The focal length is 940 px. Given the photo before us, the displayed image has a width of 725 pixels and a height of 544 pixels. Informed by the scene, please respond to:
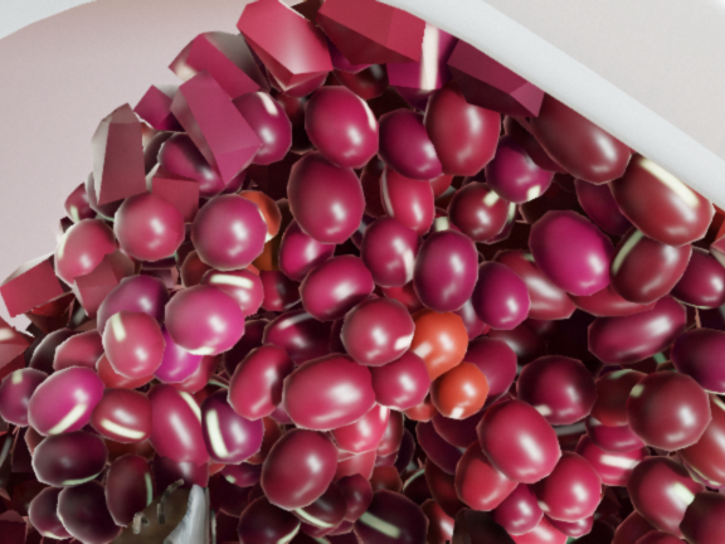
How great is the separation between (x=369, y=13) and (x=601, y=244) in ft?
0.097

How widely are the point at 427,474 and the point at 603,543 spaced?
22 millimetres

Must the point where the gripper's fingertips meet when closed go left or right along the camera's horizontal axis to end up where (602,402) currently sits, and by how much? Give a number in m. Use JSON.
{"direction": "right", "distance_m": 0.027}

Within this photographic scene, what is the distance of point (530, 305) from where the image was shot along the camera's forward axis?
0.089 m

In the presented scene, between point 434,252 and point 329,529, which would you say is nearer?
point 434,252

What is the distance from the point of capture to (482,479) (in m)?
0.089

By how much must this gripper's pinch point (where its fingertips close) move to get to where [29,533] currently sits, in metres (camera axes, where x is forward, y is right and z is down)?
(0.027, -0.040, 0.007)

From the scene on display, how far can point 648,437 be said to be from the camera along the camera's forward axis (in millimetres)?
80

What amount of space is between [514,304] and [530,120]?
0.017 metres

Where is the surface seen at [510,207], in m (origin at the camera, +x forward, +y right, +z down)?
(0.092, 0.014, -0.006)

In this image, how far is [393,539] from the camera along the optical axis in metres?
0.099

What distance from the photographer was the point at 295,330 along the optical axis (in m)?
0.091

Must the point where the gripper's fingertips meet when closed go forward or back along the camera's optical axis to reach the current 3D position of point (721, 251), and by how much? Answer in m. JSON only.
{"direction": "back", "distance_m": 0.017}

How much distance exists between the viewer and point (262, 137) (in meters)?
0.081

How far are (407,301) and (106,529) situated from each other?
0.124ft

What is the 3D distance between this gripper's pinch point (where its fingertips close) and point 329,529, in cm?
0.4

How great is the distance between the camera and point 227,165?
7.9 cm

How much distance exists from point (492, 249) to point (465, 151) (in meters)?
0.019

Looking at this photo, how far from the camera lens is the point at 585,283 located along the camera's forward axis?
85mm

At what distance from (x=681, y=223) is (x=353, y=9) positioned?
3.1cm

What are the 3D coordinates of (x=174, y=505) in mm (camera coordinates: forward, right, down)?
(88, -18, 22)

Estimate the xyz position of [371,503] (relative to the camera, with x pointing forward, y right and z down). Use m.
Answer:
(0.101, 0.001, 0.025)

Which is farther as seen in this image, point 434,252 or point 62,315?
point 62,315

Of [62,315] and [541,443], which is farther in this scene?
[62,315]

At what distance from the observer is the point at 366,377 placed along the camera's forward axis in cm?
8.3
